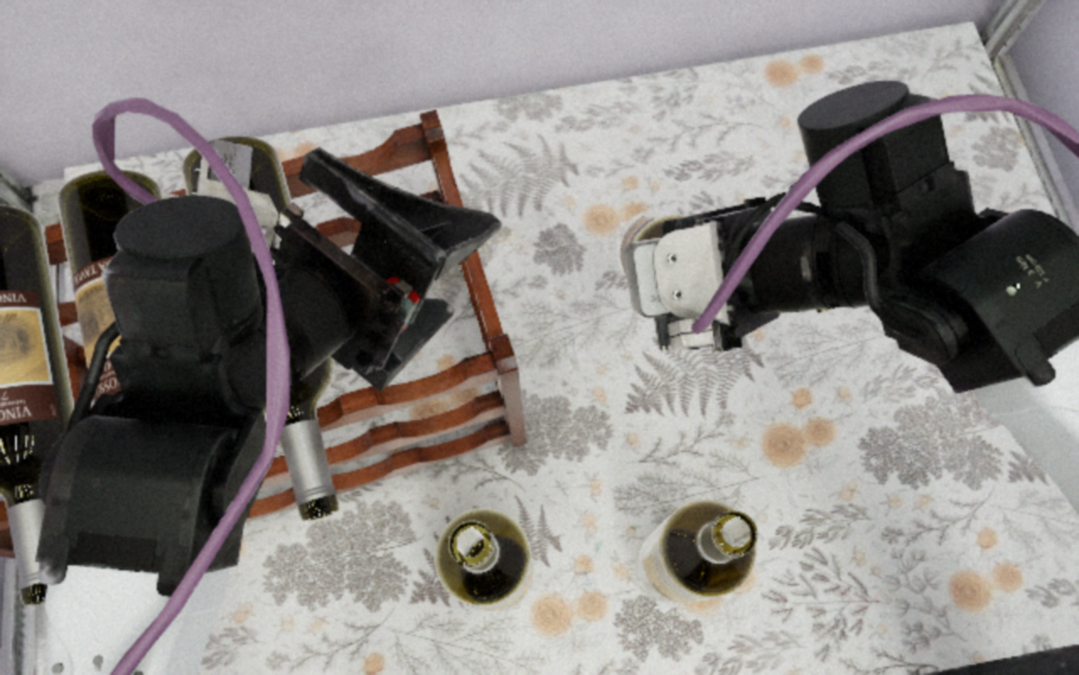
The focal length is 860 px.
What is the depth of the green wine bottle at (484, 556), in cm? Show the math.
Physical size ≈ 7.8 cm
Edge pixels: (484, 508), (484, 610)
Size in pixels = 610 − 508 = 102 px
Depth = focal length × physical size ÷ size in pixels = 860 × 7.8 ÷ 102 = 65.8 cm
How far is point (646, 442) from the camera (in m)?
0.887
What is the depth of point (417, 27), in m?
0.910
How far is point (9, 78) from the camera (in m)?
0.863
